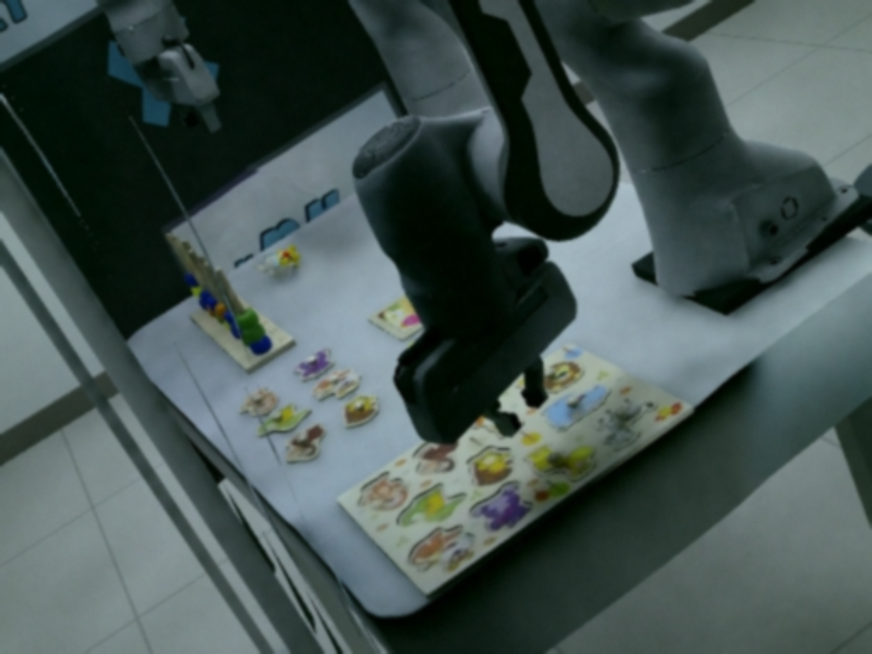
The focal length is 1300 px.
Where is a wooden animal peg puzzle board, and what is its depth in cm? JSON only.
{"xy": [443, 516], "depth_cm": 119.4}
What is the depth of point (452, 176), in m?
1.07
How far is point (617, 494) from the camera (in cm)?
116.2
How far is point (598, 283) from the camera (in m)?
1.46
